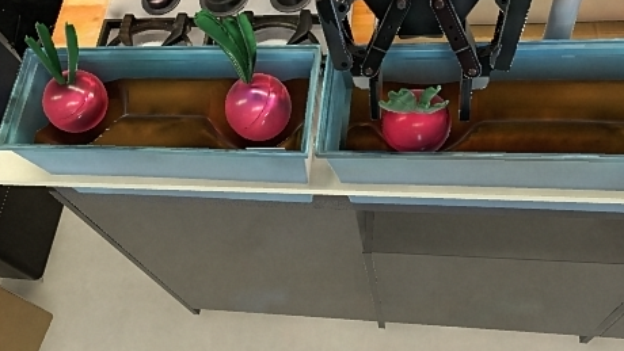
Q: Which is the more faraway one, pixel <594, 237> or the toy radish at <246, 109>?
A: pixel <594, 237>
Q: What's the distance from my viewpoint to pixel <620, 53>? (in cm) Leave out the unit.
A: 49.6
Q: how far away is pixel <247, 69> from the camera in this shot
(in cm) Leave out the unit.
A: 51.2
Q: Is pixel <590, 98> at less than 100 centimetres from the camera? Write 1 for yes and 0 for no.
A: 1
